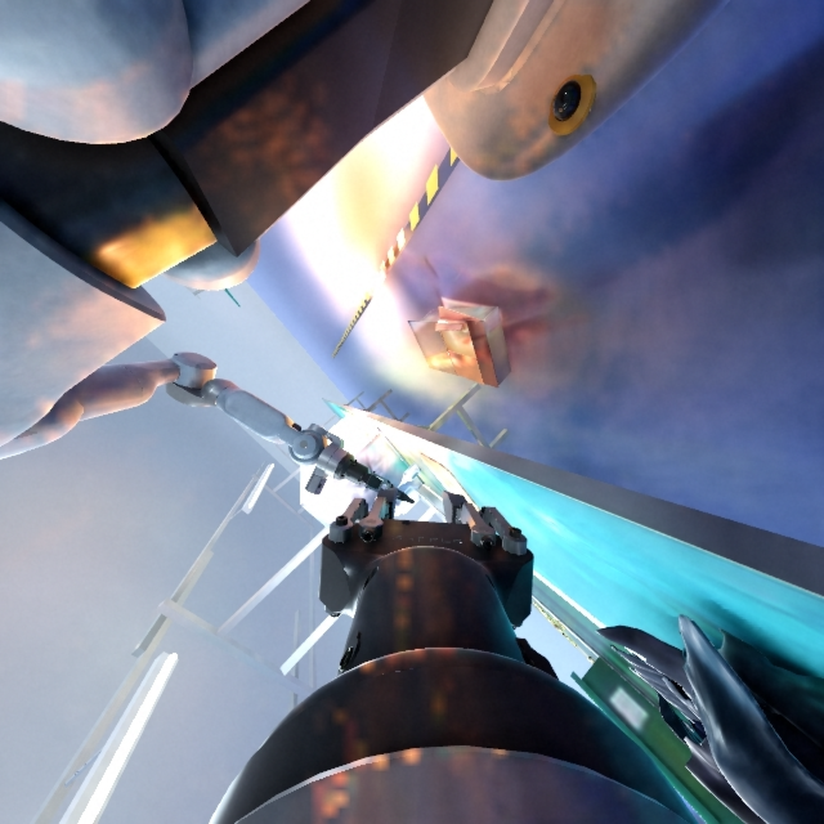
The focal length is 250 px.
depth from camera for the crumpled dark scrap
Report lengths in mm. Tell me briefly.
Somewhere near 140 millimeters.
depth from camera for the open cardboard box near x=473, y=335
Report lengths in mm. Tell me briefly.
Somewhere near 1194 millimeters.
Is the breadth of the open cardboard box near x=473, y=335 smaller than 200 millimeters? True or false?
False
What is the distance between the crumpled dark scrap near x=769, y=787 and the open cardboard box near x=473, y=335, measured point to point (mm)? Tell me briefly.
Around 1206 millimeters, point to point.
